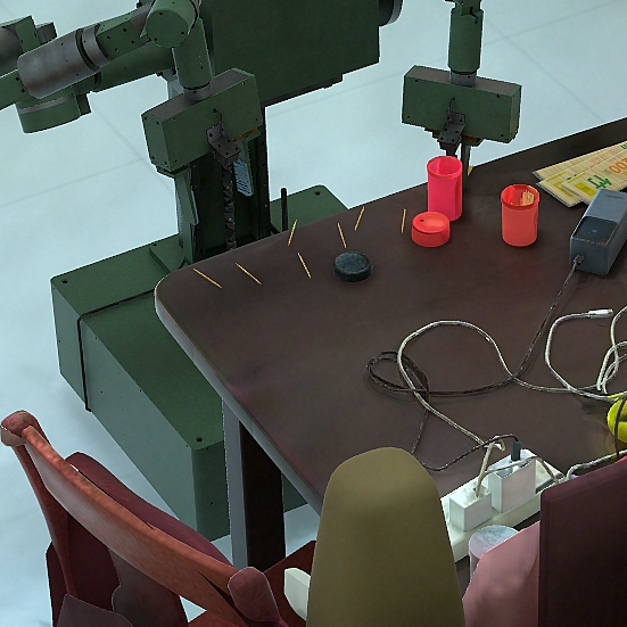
### Depth estimate for the grey power bank located at (x=599, y=223), please. Measure in cm. Answer in a sentence.
The grey power bank located at (x=599, y=223) sits about 390 cm away.

### From the camera, how far is the thin cable located at (x=580, y=261), in cm? Tell me briefly.
387 cm, roughly.

### What distance separates the pinkish-red plastic cup located at (x=439, y=192) from the camera, in cm? Answer in a sentence.
I'd estimate 397 cm.

